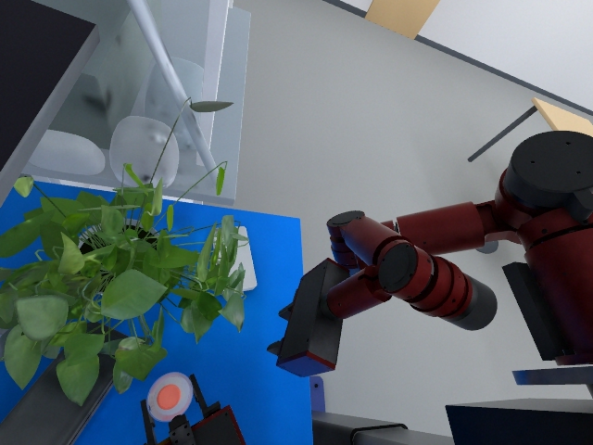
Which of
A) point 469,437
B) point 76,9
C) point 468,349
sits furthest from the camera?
point 468,349

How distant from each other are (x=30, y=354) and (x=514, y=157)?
0.76 meters

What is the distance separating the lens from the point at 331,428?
0.72 metres

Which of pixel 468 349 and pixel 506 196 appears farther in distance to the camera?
pixel 468 349

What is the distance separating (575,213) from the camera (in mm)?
335

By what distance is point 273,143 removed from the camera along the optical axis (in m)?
2.15

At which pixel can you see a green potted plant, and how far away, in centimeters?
[32, 324], 35.1 centimeters

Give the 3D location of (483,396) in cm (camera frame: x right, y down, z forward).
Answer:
(113.9, 106.0, 169.8)

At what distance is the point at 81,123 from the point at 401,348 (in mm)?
1826

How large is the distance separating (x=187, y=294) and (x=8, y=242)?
26.1cm

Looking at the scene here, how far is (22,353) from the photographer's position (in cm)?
42.0

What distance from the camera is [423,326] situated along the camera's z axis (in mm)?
1798

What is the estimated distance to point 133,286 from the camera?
1.400 ft

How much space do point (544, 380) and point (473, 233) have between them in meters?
0.22

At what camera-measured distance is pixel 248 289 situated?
2.390 feet

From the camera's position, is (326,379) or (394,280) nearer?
(394,280)

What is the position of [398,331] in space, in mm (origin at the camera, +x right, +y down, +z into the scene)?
(632, 672, 1717)

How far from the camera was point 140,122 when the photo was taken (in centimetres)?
73.3
